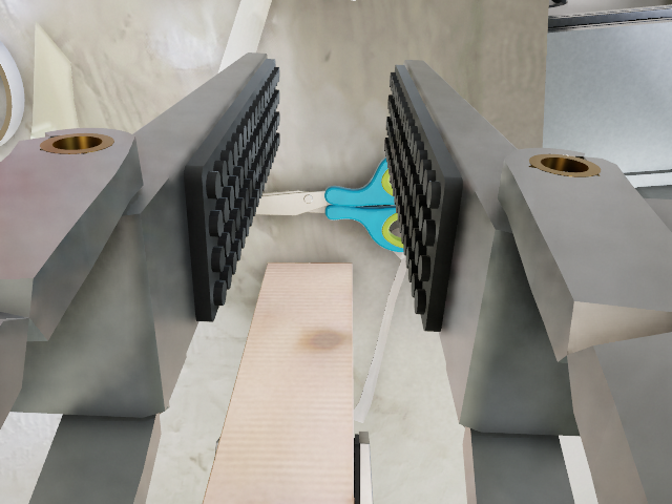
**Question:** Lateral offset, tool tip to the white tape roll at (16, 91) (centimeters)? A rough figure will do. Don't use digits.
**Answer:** Left: eighteen centimetres.

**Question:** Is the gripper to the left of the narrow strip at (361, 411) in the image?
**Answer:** Yes.

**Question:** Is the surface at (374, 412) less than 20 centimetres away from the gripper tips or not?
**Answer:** No.

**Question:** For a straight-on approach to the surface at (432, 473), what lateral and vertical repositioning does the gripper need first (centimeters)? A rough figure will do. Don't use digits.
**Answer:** Right: seven centimetres and down: thirty-three centimetres.

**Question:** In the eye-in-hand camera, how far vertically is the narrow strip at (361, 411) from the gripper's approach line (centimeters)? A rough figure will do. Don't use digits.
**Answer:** Down: twenty-seven centimetres.

